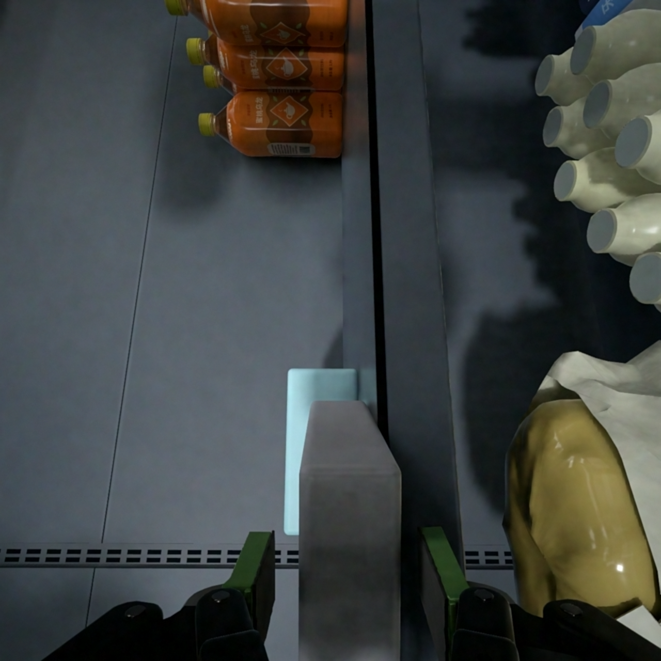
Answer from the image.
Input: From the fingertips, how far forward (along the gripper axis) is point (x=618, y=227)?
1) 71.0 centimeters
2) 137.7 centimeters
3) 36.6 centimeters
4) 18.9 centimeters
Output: 4
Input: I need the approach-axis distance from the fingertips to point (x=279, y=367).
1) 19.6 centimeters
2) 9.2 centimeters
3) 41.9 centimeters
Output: 3
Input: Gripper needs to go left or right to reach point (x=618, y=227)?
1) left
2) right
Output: 2
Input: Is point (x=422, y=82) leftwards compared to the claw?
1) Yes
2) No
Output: 2
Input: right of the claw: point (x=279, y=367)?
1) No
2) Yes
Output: 1
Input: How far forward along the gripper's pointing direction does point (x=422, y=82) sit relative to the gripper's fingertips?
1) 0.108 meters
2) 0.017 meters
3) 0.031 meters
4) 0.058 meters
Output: 4
